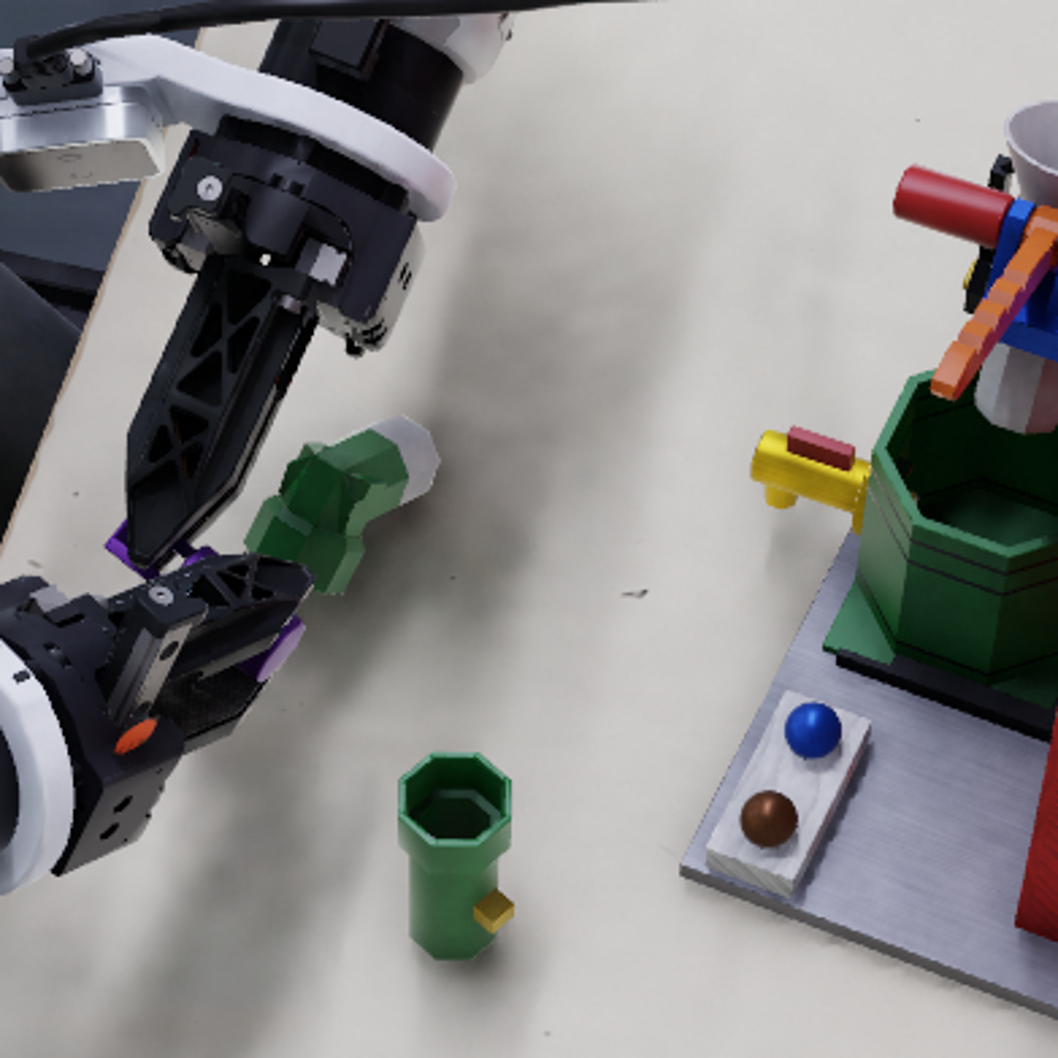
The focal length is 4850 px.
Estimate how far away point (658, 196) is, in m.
1.377
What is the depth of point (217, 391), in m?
1.192
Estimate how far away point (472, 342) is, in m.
1.351
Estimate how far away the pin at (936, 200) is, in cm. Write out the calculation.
Physical size ~ 2.8 cm
Endpoints: (895, 187), (1003, 223)
Apparent size = sqrt((1003 - 895)**2 + (223 - 187)**2) = 114 px
Depth = focal length * physical size / apparent size = 4850 * 2.8 / 114 = 119.1 cm
